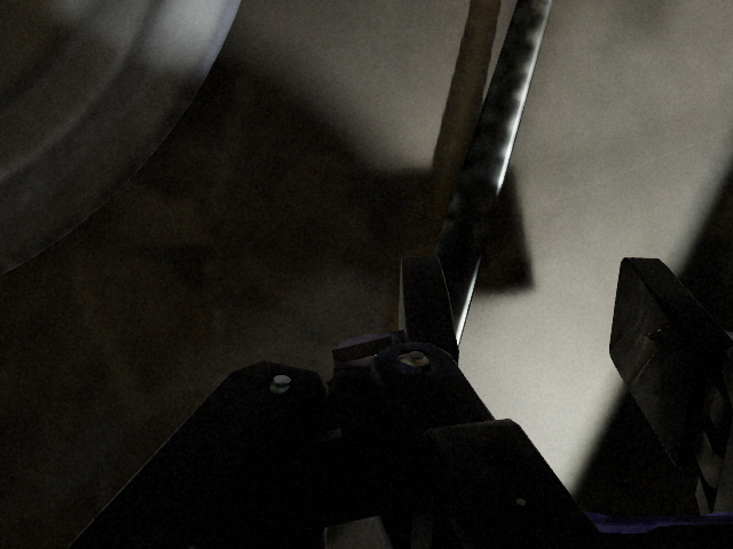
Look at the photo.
Which is the more faraway one, the surface at (215, 12) or the surface at (414, 217)?
the surface at (414, 217)
I need the depth offset of the spoon seen at (459, 269) relative to the surface at (79, 140), please.
~39mm
The surface at (206, 323) is less than 370mm from camera, true? Return a boolean.
true
Which of the two, the surface at (233, 311) or the surface at (257, 448), is further from the camera?
the surface at (233, 311)
depth from camera for the surface at (564, 307)
~211mm
Find the distance between the spoon seen at (459, 269) and the surface at (257, 448).
~103mm
